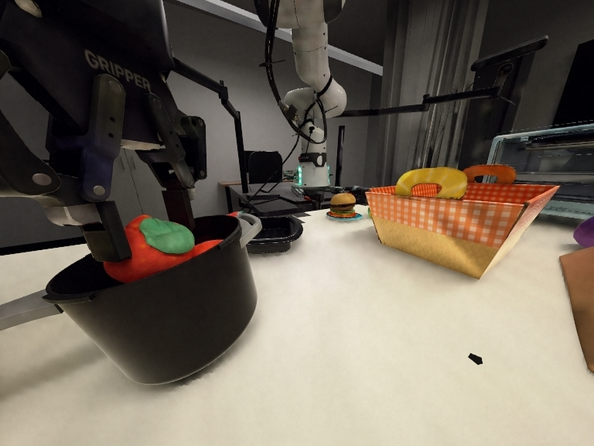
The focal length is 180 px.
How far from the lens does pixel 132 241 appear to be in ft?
0.376

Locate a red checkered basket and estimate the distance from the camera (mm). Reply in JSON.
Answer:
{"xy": [433, 204], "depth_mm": 226}

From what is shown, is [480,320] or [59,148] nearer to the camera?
[59,148]

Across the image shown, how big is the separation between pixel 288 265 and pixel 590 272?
1.147 feet

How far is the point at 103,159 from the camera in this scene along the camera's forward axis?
9.5cm

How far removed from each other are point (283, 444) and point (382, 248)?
277mm

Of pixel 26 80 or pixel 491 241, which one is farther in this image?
pixel 491 241

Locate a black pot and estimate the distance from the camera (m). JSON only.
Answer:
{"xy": [155, 341], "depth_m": 0.098}

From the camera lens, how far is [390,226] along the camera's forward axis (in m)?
0.291

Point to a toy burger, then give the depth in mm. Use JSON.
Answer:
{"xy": [345, 206], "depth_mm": 469}

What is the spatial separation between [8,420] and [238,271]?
0.504 feet

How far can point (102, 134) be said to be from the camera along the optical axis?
0.300ft

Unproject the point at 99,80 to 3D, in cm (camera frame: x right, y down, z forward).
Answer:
(-10.2, -7.4, 9.1)

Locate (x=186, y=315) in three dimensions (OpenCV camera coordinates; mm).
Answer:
(-64, 53, 102)

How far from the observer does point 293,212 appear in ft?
1.967

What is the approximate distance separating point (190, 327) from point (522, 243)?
512 mm

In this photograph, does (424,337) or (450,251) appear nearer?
(424,337)

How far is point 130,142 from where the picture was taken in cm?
11.1

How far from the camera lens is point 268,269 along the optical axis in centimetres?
25.4

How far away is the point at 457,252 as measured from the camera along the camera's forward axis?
22.6cm
